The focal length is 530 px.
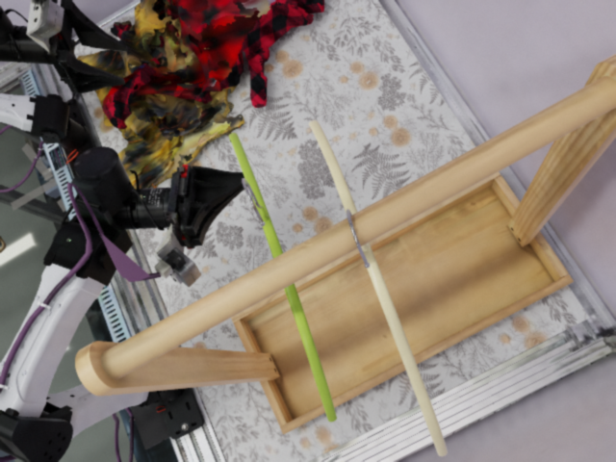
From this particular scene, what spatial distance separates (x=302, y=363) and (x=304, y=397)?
2.40 inches

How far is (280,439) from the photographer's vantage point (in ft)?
3.245

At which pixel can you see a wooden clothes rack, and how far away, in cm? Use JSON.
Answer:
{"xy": [468, 250], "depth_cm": 98.9}

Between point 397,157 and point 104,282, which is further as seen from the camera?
point 397,157

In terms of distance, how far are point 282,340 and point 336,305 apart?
124mm

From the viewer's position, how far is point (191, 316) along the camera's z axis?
469 millimetres

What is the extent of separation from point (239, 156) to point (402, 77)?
57.0 centimetres

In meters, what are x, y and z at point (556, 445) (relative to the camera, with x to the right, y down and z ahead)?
(0.264, 0.227, 0.563)

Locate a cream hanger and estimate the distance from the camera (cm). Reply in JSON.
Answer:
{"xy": [408, 360], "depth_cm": 51.5}

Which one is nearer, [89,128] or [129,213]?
[129,213]

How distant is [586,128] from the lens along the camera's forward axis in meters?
0.523

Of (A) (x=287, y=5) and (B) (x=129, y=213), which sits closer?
(B) (x=129, y=213)

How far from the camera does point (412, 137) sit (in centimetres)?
107.4

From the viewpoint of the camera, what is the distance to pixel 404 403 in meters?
0.958

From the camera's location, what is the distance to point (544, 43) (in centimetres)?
67.4

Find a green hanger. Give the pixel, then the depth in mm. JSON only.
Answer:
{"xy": [289, 291], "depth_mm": 573}

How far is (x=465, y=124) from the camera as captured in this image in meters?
1.069

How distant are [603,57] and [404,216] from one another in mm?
316

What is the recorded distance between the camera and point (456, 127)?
105.9 centimetres

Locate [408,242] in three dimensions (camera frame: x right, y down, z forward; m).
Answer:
(0.193, 0.021, 1.016)
